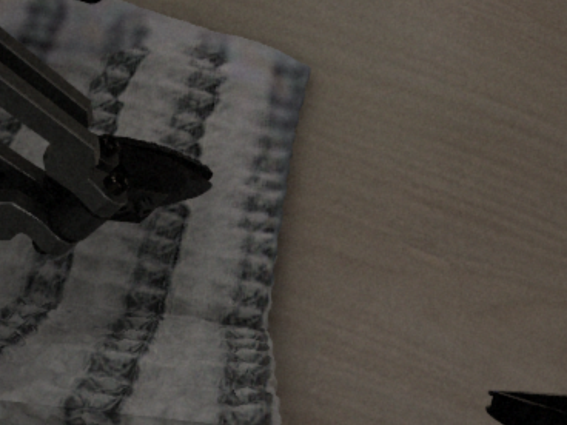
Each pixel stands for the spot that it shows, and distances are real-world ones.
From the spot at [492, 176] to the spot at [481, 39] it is 8.8 cm.
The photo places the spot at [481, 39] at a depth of 30.5 cm.
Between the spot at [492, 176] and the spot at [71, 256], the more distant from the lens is the spot at [492, 176].
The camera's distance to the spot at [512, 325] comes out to 23.3 cm.
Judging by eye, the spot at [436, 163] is 26.3 cm from the camera.
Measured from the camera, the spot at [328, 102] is 26.7 cm away.
